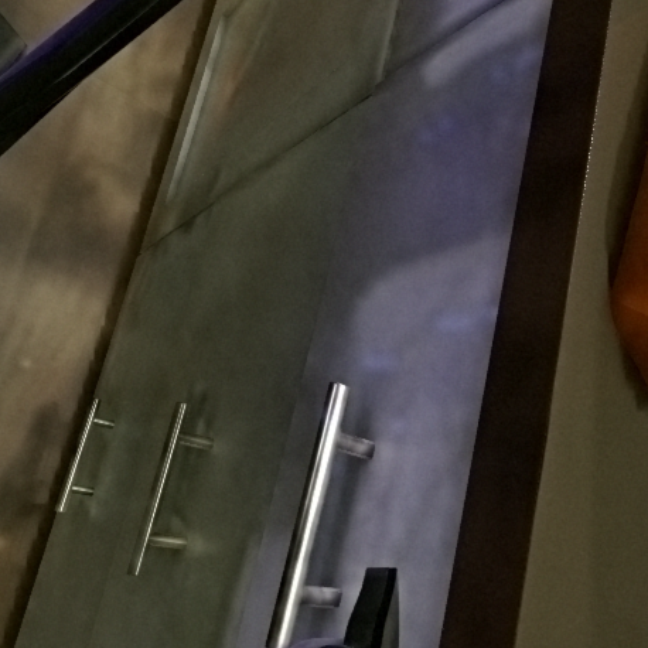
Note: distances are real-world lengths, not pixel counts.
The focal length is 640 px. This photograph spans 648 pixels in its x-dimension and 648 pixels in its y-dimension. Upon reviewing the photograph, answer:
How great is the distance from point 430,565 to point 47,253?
0.909m

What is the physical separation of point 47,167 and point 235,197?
1.631ft

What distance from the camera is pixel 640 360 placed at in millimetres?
257

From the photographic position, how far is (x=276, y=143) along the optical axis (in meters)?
0.645

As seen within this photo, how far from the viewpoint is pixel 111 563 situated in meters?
0.646

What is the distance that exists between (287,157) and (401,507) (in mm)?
383

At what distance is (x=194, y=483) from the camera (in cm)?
53.0

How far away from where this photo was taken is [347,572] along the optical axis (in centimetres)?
31.4

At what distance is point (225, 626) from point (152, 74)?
97.5 cm

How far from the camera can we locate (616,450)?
247 mm

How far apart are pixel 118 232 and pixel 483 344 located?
0.903 meters

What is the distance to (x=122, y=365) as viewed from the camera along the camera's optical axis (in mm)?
863

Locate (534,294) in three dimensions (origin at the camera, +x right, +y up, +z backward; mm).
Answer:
(89, 12, -259)

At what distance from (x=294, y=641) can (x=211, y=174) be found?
0.585 metres

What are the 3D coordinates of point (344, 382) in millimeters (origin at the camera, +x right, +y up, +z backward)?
(15, -36, -379)

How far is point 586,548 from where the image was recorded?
0.230 m

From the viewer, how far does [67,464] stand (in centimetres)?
101.0

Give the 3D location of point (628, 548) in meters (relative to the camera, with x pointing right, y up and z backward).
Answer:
(0.129, -0.096, -0.244)
